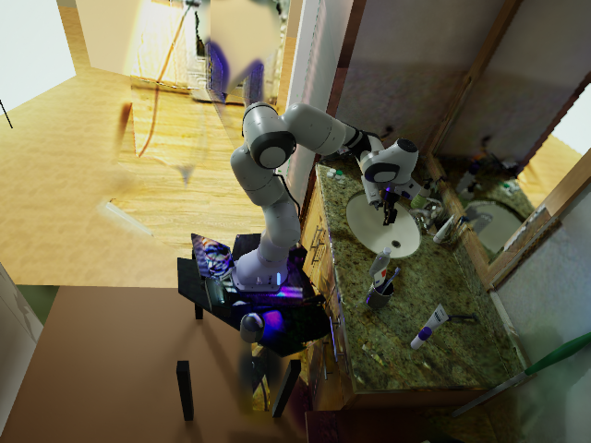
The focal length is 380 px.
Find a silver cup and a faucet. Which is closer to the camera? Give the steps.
Silver cup: pixel (377, 302), depth ≈ 137.4 cm
Faucet: pixel (428, 223), depth ≈ 176.5 cm
Comparison: 137.4 < 176.5
Answer: silver cup
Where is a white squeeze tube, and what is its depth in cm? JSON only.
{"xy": [441, 317], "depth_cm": 129.3}
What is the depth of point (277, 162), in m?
0.984
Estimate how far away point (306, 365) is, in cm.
209.6
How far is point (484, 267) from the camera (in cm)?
149.3
